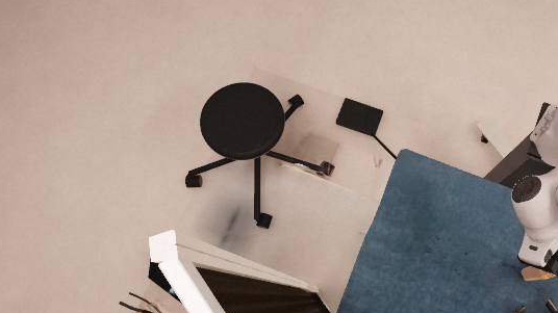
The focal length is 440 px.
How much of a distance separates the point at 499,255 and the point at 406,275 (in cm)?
29.9

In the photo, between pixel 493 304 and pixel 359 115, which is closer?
pixel 493 304

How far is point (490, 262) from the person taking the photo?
4.087 feet

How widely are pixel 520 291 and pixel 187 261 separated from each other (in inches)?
47.61

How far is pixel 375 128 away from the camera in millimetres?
2186

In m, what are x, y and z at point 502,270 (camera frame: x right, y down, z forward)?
(0.677, 0.350, 1.232)

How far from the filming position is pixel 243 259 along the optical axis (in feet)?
1.783

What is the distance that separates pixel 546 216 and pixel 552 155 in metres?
0.536

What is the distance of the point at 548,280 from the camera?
1.202m

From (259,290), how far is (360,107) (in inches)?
68.70

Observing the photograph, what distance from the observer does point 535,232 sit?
0.895 metres

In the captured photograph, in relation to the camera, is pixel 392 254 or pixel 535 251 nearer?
pixel 535 251

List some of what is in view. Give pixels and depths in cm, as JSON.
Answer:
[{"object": "stool", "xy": [261, 118], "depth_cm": 182.0}, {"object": "flat black box", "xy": [363, 118], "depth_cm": 221.3}]

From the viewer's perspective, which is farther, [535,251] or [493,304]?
[493,304]

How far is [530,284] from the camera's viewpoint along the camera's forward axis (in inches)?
47.49

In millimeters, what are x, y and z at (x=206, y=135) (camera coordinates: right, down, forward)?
(-262, -75, 1823)

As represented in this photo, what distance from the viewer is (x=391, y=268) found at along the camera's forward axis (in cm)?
128.4

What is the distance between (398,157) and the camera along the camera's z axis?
1.400 metres
